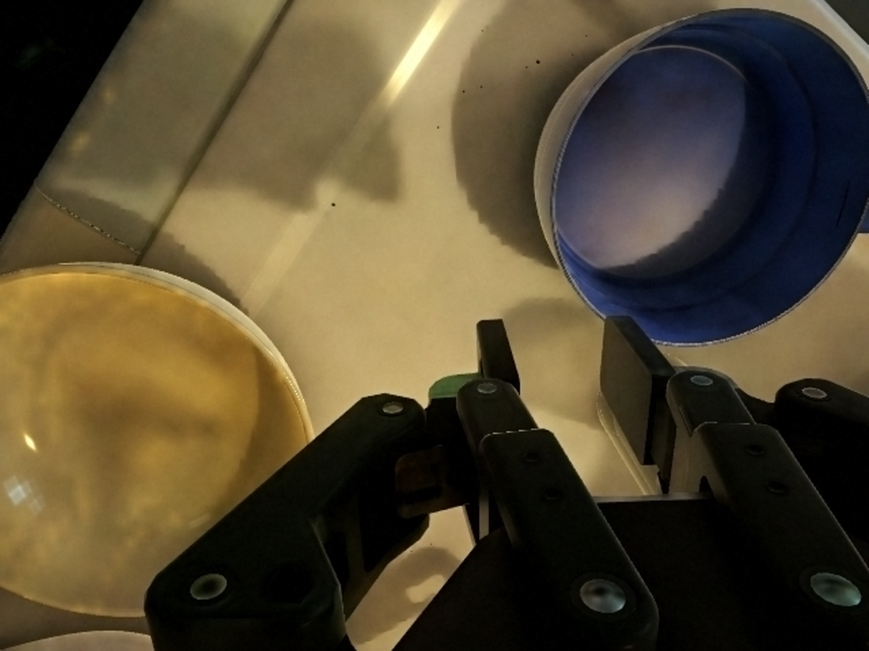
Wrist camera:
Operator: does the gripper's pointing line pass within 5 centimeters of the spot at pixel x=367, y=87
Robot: no
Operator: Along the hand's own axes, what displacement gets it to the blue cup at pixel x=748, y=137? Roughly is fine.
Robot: 9 centimeters right, 4 centimeters up, 10 centimeters forward
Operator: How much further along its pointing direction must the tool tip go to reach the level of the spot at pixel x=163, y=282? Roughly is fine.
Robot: 4 centimeters
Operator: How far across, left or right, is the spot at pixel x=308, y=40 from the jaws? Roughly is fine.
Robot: 7 centimeters left
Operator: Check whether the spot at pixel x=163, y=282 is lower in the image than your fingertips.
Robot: no
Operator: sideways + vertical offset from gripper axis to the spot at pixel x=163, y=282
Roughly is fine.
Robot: 11 centimeters left, 1 centimeter up
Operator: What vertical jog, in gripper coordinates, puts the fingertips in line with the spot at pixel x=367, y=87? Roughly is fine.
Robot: 6 centimeters up
